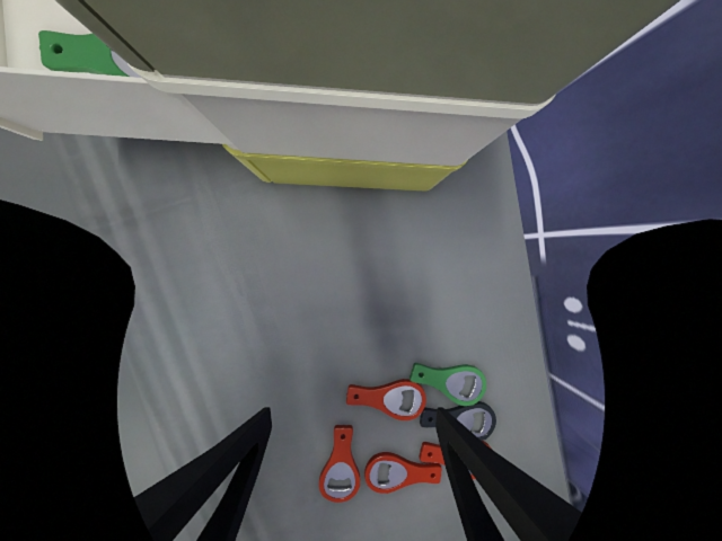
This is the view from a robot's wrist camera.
**how far away is the green bottle opener at [438, 378] from the camera in this shot
(A) 249 mm
(B) 123 mm
(C) 502 mm**
A

**Camera distance of the surface at [217, 73]?
(A) 20 mm
(B) 87 mm
(C) 33 mm
(D) 54 mm**
B

**Roughly how far is the green bottle opener at [438, 378] from the red bottle opener at [340, 460] in the actual scene?
(A) 48 mm
(B) 151 mm
(C) 266 mm
(D) 85 mm**
B

**What's the as-the-crow-flies distance from the surface at [165, 15] to the surface at [579, 10]?
(A) 126 mm
(B) 58 mm**
A

